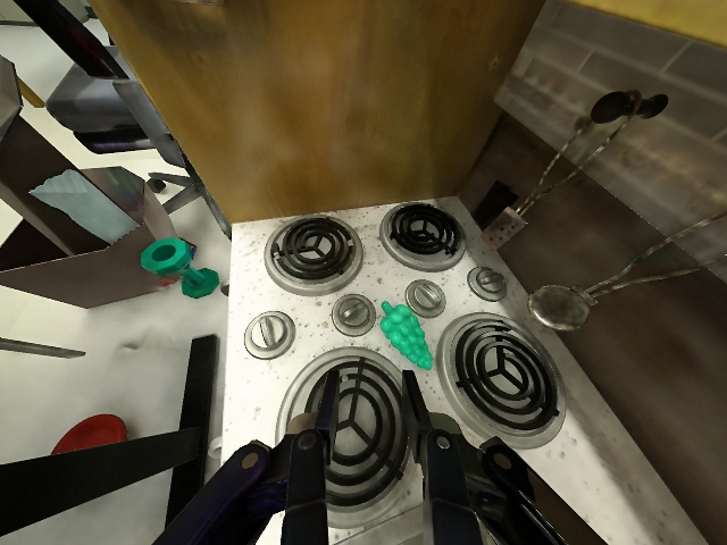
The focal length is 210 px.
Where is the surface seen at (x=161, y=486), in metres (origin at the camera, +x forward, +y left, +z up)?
(0.557, 0.535, -0.568)

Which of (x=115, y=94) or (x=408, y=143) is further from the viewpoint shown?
(x=115, y=94)

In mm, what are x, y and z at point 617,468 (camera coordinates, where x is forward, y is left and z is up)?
(198, -240, -185)

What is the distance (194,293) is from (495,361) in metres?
0.991

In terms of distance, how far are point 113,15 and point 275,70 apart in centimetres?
10.2

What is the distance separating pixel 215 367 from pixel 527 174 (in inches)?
37.24

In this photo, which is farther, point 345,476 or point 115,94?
point 115,94

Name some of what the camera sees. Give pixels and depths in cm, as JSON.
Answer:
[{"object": "green toy", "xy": [394, 329], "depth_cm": 21.9}, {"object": "hanging spoon", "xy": [562, 309], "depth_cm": 20.1}, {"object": "hob knob", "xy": [266, 334], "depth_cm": 21.4}, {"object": "pale blue-grey sheet", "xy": [84, 203], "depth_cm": 54.0}, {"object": "hanging spatula", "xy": [510, 220], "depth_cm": 23.0}]

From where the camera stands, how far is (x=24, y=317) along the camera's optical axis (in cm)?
74.0

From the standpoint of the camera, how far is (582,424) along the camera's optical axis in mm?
215

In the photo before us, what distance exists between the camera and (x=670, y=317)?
174mm

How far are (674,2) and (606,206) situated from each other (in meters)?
0.196

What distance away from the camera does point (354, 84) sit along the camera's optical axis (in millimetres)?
210

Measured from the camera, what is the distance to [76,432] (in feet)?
1.863

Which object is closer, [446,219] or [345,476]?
[345,476]

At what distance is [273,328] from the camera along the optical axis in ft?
0.744

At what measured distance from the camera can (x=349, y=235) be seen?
0.294 m

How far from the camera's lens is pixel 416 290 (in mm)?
267
